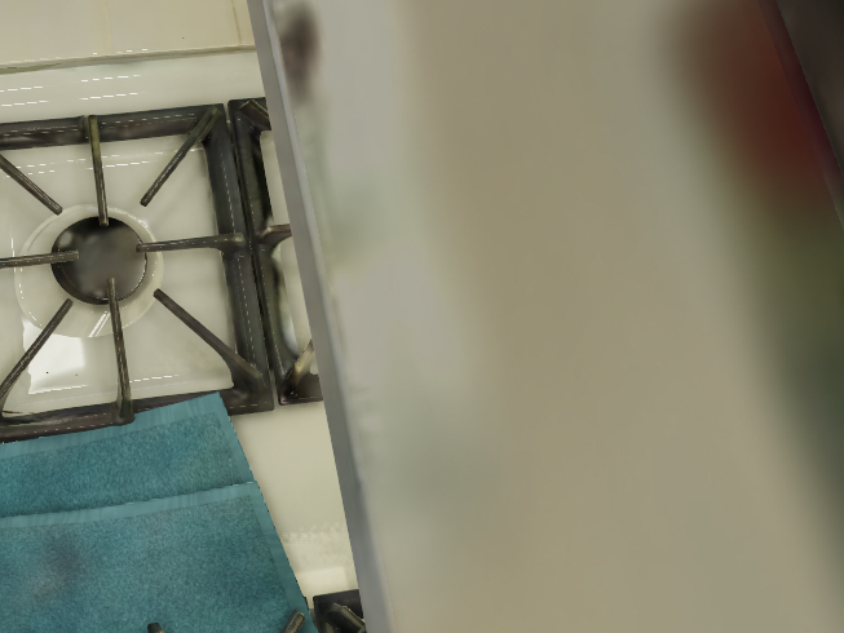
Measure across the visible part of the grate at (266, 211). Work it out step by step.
True size: about 25.3 cm
Opposite edges: (246, 98), (301, 402)
Size in the image = sqrt((301 - 246)^2 + (402 - 98)^2) = 309 px
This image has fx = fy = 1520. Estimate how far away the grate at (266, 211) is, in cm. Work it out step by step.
Distance from the camera = focal length * true size / size in the image = 1520 * 25.3 / 309 = 124.5 cm
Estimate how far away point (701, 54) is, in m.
0.477
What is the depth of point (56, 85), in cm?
125.4
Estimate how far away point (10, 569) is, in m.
1.052
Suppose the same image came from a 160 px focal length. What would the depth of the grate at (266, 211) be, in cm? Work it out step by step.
Distance from the camera = focal length * true size / size in the image = 160 * 25.3 / 309 = 13.1 cm
